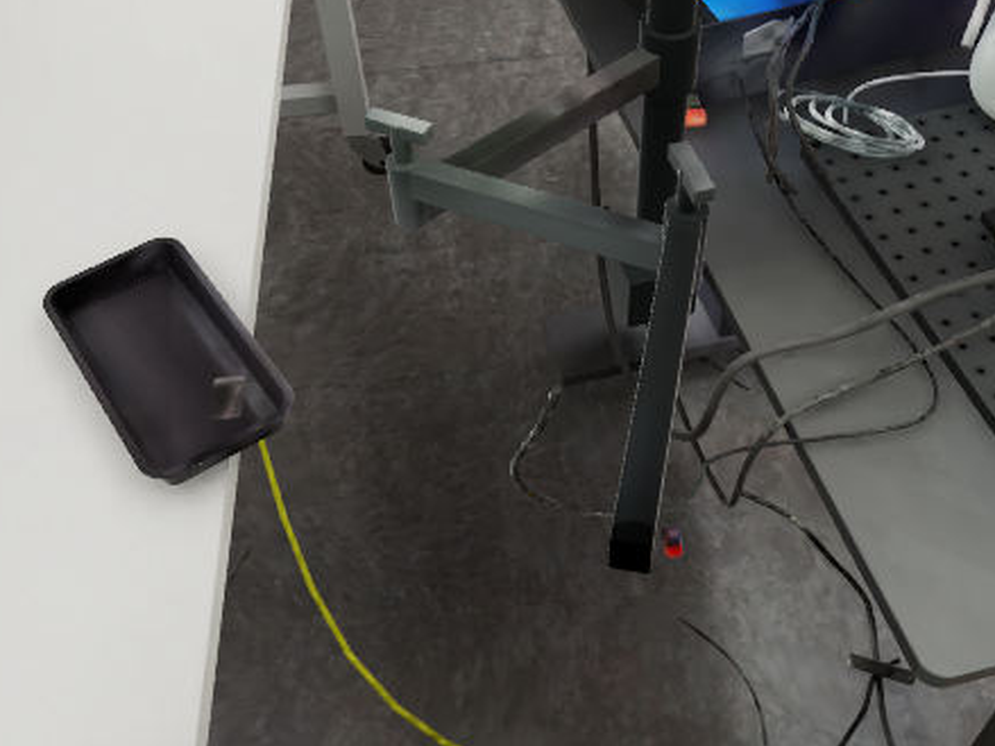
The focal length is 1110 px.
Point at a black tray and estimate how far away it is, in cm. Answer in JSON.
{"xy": [137, 300], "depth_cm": 91.0}
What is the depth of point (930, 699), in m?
1.458
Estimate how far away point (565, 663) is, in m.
1.525
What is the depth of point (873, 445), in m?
0.797
